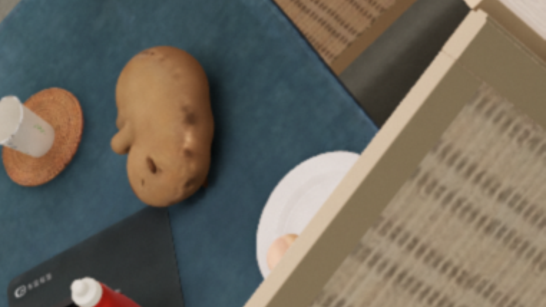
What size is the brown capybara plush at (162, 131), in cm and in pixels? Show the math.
Real size ≈ 22.1 cm
Opposite edges: (155, 206), (171, 46)
Size in the image = √((171 − 155)² + (206 − 46)²) = 161 px
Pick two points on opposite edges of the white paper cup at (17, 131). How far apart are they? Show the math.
Real size ≈ 6.2 cm
Opposite edges: (6, 146), (33, 113)
Size in the image = √((33 − 6)² + (146 − 113)²) = 43 px
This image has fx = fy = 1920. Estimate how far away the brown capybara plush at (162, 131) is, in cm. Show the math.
Distance = focal length × real size / size in the image = 1920 × 22.1 / 161 = 263.6 cm
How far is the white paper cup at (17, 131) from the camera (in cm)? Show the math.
Distance = focal length × real size / size in the image = 1920 × 6.2 / 43 = 276.8 cm
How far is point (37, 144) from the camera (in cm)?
281.5
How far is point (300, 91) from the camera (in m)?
2.568
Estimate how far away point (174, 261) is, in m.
2.616
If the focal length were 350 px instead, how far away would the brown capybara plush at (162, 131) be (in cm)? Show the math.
Distance = focal length × real size / size in the image = 350 × 22.1 / 161 = 48.0 cm
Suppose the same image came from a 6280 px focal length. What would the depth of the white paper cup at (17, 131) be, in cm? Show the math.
Distance = focal length × real size / size in the image = 6280 × 6.2 / 43 = 905.5 cm
